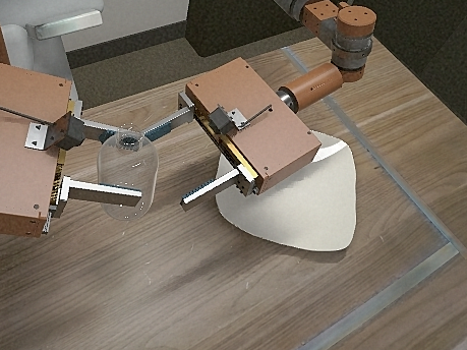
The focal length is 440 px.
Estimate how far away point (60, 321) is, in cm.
53.6
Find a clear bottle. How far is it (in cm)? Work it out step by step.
Pixel: (112, 160)
Opposite edges: (97, 172), (157, 172)
Apparent span = 157 - 97 = 60 px
Real span ≈ 5.8 cm
Distance from the camera = focal length * real span / apparent span = 440 * 5.8 / 60 = 42.5 cm
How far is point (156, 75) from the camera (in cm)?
197.9
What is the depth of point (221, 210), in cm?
62.5
